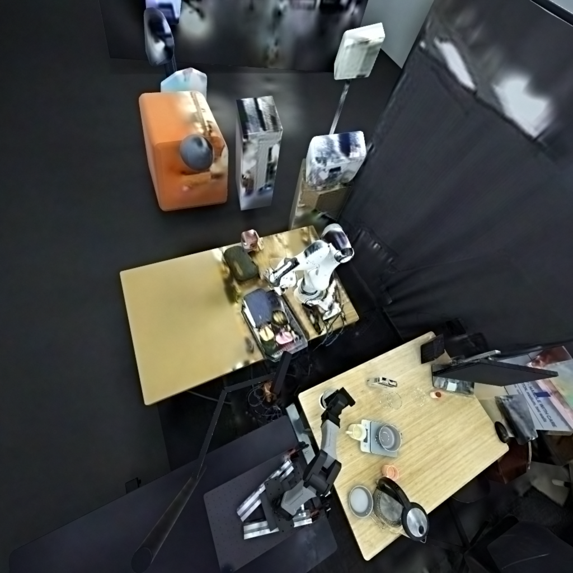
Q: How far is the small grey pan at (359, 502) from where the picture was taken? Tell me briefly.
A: Close to 122 centimetres.
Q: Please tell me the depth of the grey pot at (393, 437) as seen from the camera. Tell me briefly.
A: Roughly 135 centimetres from the viewpoint.
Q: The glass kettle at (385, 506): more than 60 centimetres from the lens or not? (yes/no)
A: yes
